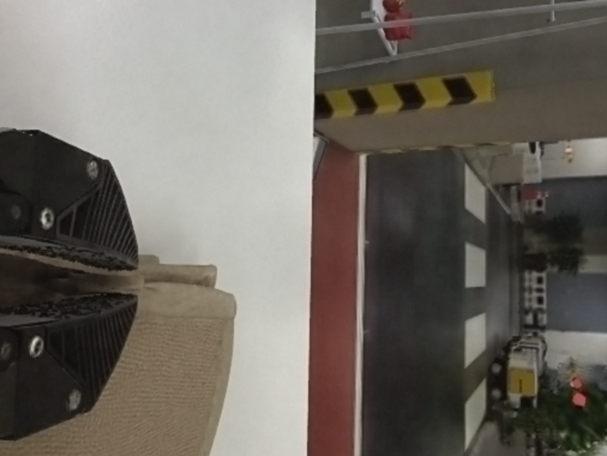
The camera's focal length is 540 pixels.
### which is deeper the rack at (377, 10) or the spot at pixel (122, 121)
The rack at (377, 10)

### Tell me the distance from the viewpoint to the spot at pixel (190, 27). Roughly is fine. Say it as you would aloud.
Thirty-five centimetres

### Measure how far the spot at pixel (180, 186) and the rack at (377, 10) are from each other. Roughly is fine. Say it as you would aloud.
One hundred sixty-six centimetres

### What's nearer the camera in this picture, the spot at pixel (180, 186) or the spot at pixel (414, 84)?
The spot at pixel (180, 186)

### For the spot at pixel (82, 357) and the spot at pixel (101, 264), which is farther from the camera?
The spot at pixel (101, 264)

